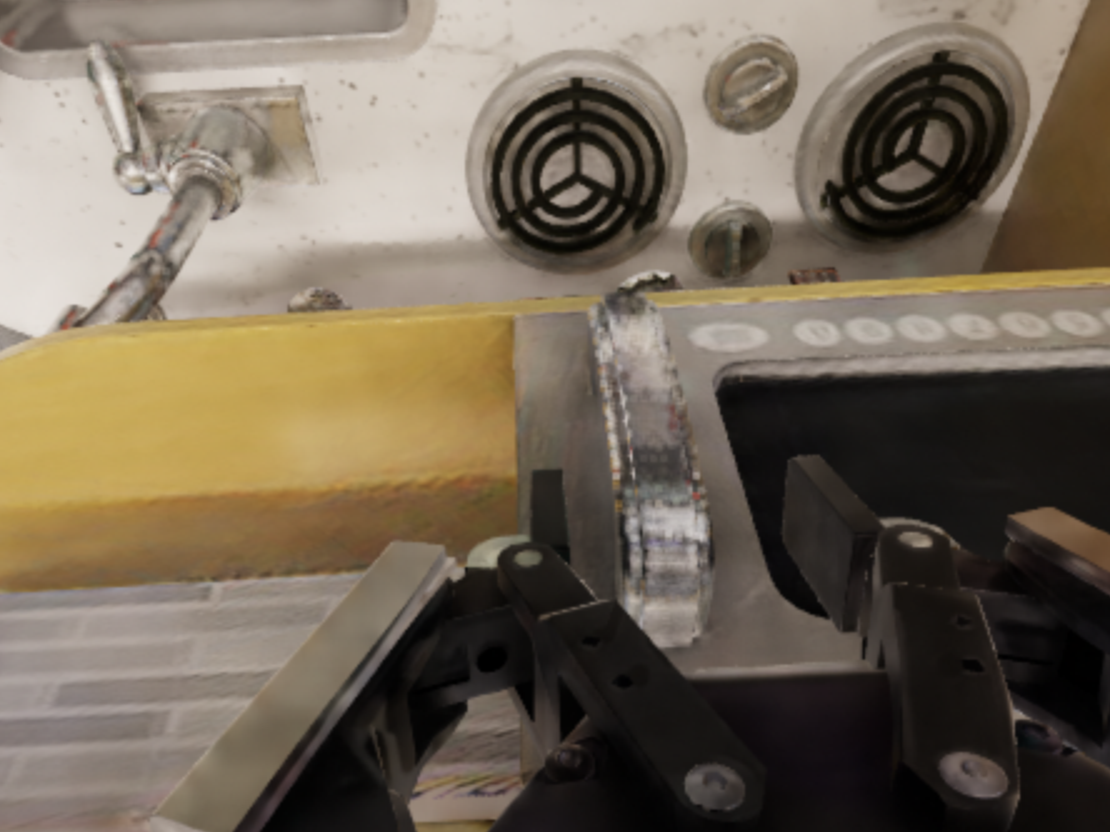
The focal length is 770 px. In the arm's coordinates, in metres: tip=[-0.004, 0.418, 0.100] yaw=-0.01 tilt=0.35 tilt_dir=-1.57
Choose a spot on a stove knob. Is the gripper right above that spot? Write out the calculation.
Stove knob: pixel (746, 93)
Going straight down, the gripper lands at: (635, 322)
Error right in the picture: about 0.094 m
Error up in the picture: about -0.031 m, ignoring height (the point only appears above the landing spot because of the viewpoint)
Picture right, in the arm's axes = (cos(yaw), sin(yaw)) = (cos(-0.01), sin(-0.01)) = (1.000, -0.010)
Picture up, in the arm's axes = (-sin(yaw), cos(yaw)) = (0.010, 1.000)
Move = error right * picture right + error up * picture up = 0.094 * (1.000, -0.010) + (-0.031) * (0.010, 1.000) = (0.094, -0.032) m
Goal = tip + move = (-0.004, 0.418) + (0.094, -0.032) = (0.090, 0.386) m
Distance to move = sqrt(0.094^2 + (-0.032)^2) = 0.099 m
Lined up (within 0.02 m)? 0.099 >= 0.02, so no
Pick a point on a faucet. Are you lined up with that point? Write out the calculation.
Faucet: pixel (136, 281)
Going straight down, the gripper lands at: (635, 322)
Error right in the picture: about -0.200 m
Error up in the picture: about -0.041 m, ignoring height (the point only appears above the landing spot because of the viewpoint)
Picture right, in the arm's axes = (cos(yaw), sin(yaw)) = (cos(-0.01), sin(-0.01)) = (1.000, -0.010)
Picture up, in the arm's axes = (-sin(yaw), cos(yaw)) = (0.010, 1.000)
Move = error right * picture right + error up * picture up = -0.200 * (1.000, -0.010) + (-0.041) * (0.010, 1.000) = (-0.200, -0.039) m
Goal = tip + move = (-0.004, 0.418) + (-0.200, -0.039) = (-0.204, 0.379) m
Distance to move = sqrt((-0.200)^2 + (-0.039)^2) = 0.204 m
Lined up (within 0.02 m)? 0.204 >= 0.02, so no
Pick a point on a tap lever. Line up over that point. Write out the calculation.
Tap lever: pixel (111, 93)
Going straight down, the gripper lands at: (635, 322)
Error right in the picture: about -0.244 m
Error up in the picture: about -0.007 m, ignoring height (the point only appears above the landing spot because of the viewpoint)
Picture right, in the arm's axes = (cos(yaw), sin(yaw)) = (cos(-0.01), sin(-0.01)) = (1.000, -0.010)
Picture up, in the arm's axes = (-sin(yaw), cos(yaw)) = (0.010, 1.000)
Move = error right * picture right + error up * picture up = -0.244 * (1.000, -0.010) + (-0.007) * (0.010, 1.000) = (-0.244, -0.005) m
Goal = tip + move = (-0.004, 0.418) + (-0.244, -0.005) = (-0.248, 0.413) m
Distance to move = sqrt((-0.244)^2 + (-0.005)^2) = 0.244 m
Lined up to begin with (within 0.02 m)? 0.244 >= 0.02, so no
